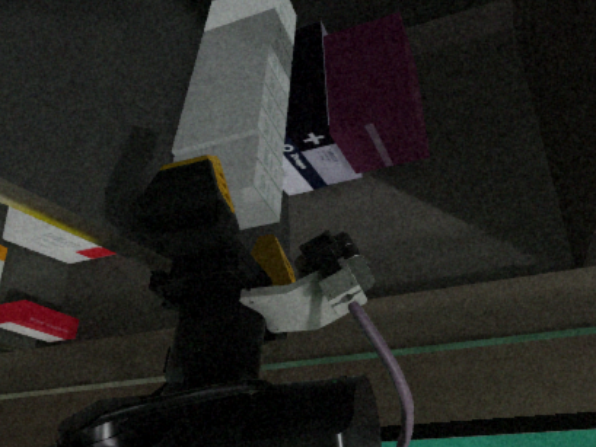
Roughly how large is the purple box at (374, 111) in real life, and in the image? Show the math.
Physical size ≈ 15.7 cm
Opposite edges: (360, 24), (384, 167)
Size in pixels = √((384 − 360)² + (167 − 24)²) = 145 px
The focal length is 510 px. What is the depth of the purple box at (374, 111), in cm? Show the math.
Depth = focal length × physical size / size in pixels = 510 × 15.7 / 145 = 55.2 cm
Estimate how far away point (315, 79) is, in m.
0.55
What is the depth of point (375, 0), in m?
0.59
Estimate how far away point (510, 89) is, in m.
0.60
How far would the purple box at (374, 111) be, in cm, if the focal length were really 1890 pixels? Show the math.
Depth = focal length × physical size / size in pixels = 1890 × 15.7 / 145 = 204.6 cm
